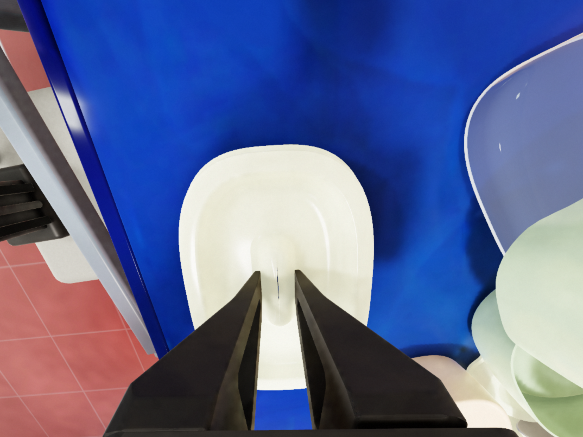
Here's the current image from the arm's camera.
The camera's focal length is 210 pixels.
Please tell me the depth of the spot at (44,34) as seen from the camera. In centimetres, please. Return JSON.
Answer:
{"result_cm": 10}
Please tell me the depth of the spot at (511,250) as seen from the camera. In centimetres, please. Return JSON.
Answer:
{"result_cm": 11}
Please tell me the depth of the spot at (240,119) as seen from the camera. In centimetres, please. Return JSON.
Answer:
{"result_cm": 12}
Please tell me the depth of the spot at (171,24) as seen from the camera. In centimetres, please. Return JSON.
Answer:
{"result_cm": 10}
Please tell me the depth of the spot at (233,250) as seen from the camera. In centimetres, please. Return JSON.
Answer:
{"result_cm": 11}
